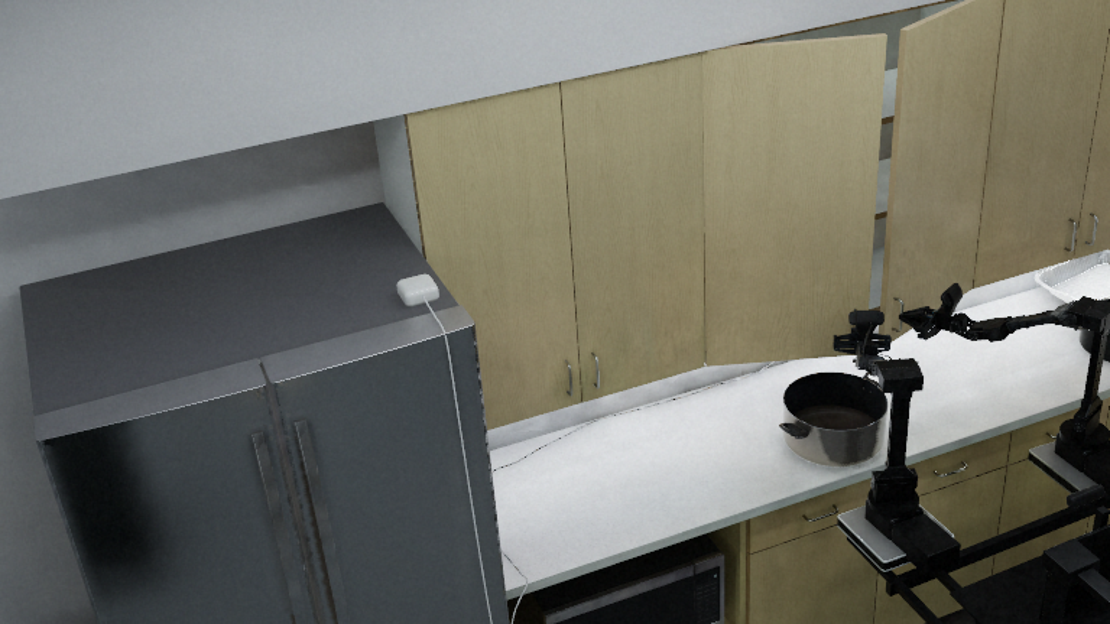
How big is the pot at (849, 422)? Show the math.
True size ≈ 29.4 cm
Edge pixels: (782, 418), (887, 418)
Size in pixels = 887 - 782 = 105 px
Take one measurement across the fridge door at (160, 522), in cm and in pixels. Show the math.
True size ≈ 44.8 cm
Edge pixels: (71, 545), (290, 490)
Size in pixels = √((290 - 71)² + (545 - 490)²) = 226 px
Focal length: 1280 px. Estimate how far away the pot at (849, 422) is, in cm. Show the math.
Distance = focal length · true size / size in pixels = 1280 · 29.4 / 105 = 358.4 cm
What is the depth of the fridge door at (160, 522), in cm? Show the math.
Distance = focal length · true size / size in pixels = 1280 · 44.8 / 226 = 253.7 cm
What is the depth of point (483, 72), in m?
2.90
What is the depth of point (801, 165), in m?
3.27
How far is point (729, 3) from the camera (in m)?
3.06
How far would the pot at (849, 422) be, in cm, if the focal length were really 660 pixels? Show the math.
Distance = focal length · true size / size in pixels = 660 · 29.4 / 105 = 184.8 cm
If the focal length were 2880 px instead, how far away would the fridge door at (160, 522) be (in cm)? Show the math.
Distance = focal length · true size / size in pixels = 2880 · 44.8 / 226 = 570.9 cm
